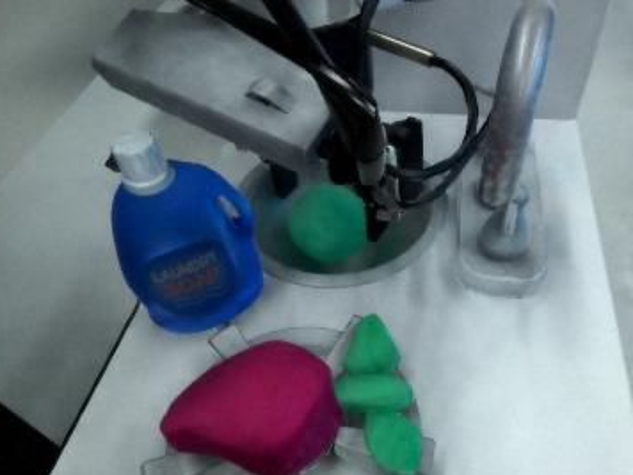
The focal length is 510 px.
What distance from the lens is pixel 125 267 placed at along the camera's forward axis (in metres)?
0.29

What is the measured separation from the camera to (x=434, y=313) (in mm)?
314

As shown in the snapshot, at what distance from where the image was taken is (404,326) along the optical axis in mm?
310

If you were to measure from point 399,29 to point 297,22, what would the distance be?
0.28m

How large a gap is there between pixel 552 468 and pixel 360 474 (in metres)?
0.10

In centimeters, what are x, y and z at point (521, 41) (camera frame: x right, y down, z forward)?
(8.8, -8.4, 21.5)

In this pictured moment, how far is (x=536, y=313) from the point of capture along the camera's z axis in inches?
11.95

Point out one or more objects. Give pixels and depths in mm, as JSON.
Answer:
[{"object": "grey tap spout", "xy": [528, 38], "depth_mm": 214}, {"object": "tap knob", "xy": [496, 239], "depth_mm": 303}, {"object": "blue detergent bottle", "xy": [164, 269], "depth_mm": 282}, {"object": "pink beet toy", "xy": [288, 422], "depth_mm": 220}, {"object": "green round toy", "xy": [340, 221], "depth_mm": 393}]

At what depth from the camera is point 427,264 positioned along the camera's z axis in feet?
1.12

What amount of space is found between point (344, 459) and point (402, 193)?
0.16 m

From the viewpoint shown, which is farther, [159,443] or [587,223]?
[587,223]

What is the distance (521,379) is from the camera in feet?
0.91

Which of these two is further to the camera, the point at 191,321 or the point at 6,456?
the point at 6,456

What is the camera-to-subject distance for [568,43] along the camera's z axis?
0.39m

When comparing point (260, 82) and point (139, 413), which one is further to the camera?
point (139, 413)

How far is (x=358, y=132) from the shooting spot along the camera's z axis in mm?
180

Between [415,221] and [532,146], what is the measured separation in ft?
0.35

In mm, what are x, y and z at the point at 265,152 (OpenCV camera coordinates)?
(-21, -37, 229)
